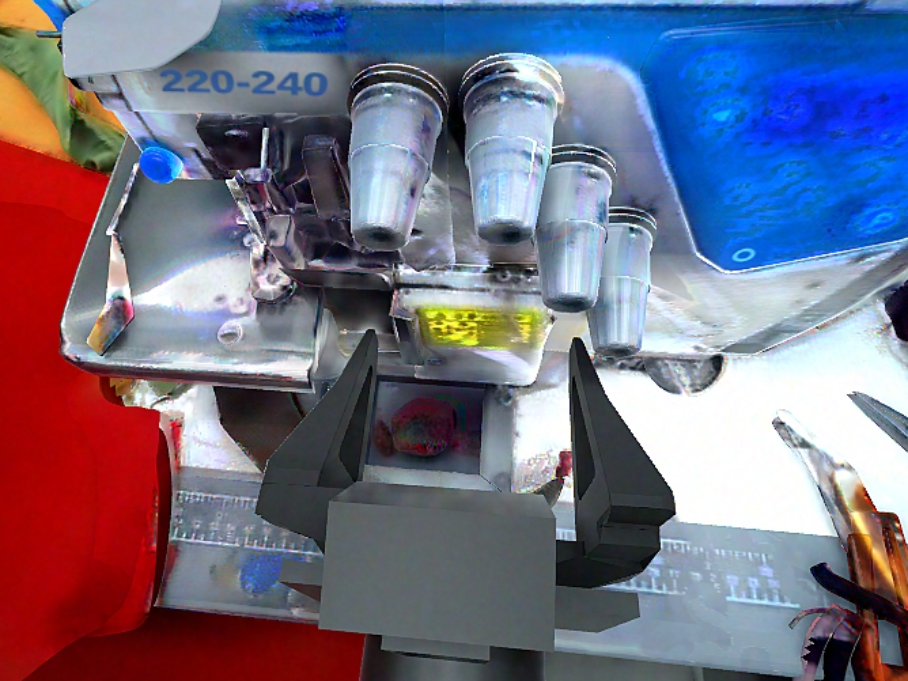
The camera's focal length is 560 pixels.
Estimate the physical length of the overlock machine tension knob near (514, 178) from the picture. [cm] Answer in a sentence.
The object referred to as the overlock machine tension knob near (514, 178) is roughly 4.4cm long.

how far the orange thread snips near (862, 537) from the overlock machine tension knob near (514, 178)
[cm] Answer in a sentence.
distance from the orange thread snips near (862, 537) to the overlock machine tension knob near (514, 178) is roughly 27.4cm

The overlock machine tension knob near (514, 178) — how wide is it in reality in cm? Answer in a sentence.
Edge to edge, the overlock machine tension knob near (514, 178) spans 2.3cm.

How far is the orange thread snips from me, looking through this camera in cm? Answer in a sentence.
The camera's distance to the orange thread snips comes out to 27.3cm.

